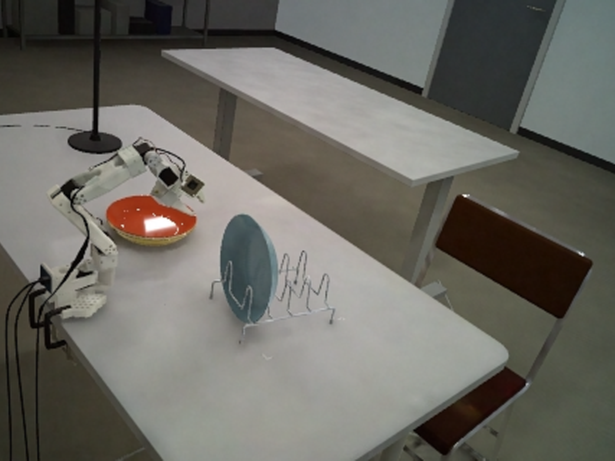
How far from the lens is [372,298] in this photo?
4.234ft

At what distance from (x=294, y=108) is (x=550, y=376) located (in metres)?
1.438

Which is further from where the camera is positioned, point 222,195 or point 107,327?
point 222,195

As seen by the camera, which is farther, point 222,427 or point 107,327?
point 107,327

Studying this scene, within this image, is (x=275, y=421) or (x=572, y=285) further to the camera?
(x=572, y=285)

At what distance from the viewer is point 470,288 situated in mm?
2837

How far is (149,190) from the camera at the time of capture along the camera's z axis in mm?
1535

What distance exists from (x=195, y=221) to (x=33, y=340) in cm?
100.2

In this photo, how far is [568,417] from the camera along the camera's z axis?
2.180 m

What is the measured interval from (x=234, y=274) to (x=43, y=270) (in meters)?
0.343

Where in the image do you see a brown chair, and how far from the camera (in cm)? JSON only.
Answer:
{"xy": [559, 268], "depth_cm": 152.3}

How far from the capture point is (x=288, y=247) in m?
1.417

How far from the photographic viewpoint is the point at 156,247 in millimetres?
1310

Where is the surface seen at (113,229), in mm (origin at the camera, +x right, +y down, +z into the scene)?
(-436, -2, 1339)

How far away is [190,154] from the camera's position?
1.786 metres

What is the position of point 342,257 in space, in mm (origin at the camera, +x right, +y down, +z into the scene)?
(81, 63, 1422)

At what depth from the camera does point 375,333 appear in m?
1.185

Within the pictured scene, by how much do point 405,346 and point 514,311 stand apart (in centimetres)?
173.6
